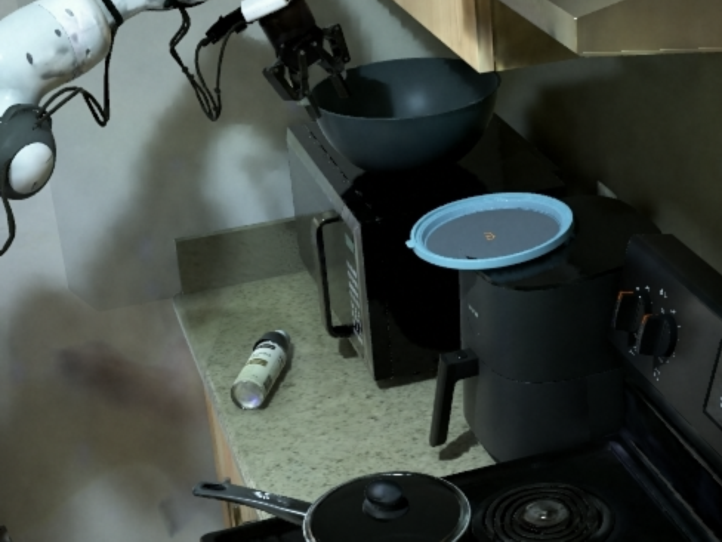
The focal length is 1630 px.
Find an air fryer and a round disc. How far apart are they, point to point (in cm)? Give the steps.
Air fryer: pixel (552, 413), depth ~ 212.9 cm
Round disc: pixel (515, 218), depth ~ 226.5 cm
Difference across the image ~ 26.2 cm
Depth difference = 226.5 - 212.9 = 13.6 cm
Distance = sqrt(difference across the image**2 + depth difference**2) = sqrt(26.2**2 + 13.6**2) = 29.5 cm
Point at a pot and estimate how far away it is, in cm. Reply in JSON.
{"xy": [283, 511], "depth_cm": 188.3}
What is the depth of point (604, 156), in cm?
242.2
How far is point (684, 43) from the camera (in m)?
1.166
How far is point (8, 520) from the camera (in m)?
2.888
